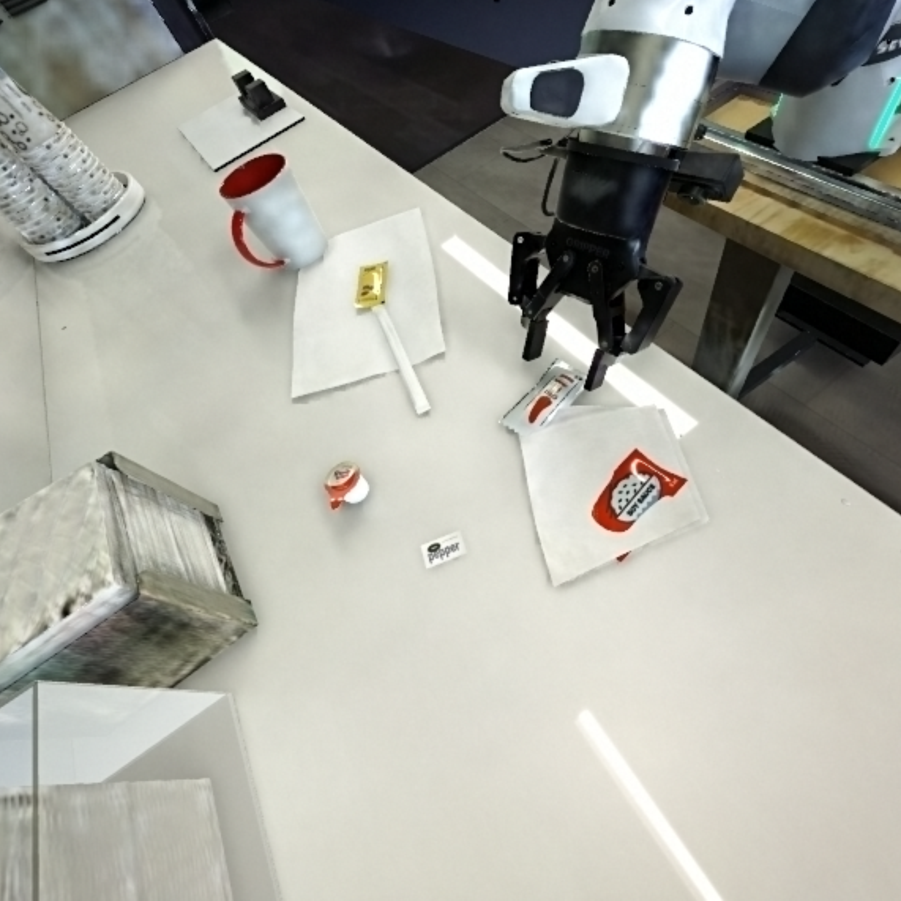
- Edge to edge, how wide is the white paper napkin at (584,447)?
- 12.9 cm
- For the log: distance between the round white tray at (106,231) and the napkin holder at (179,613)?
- 82.1 cm
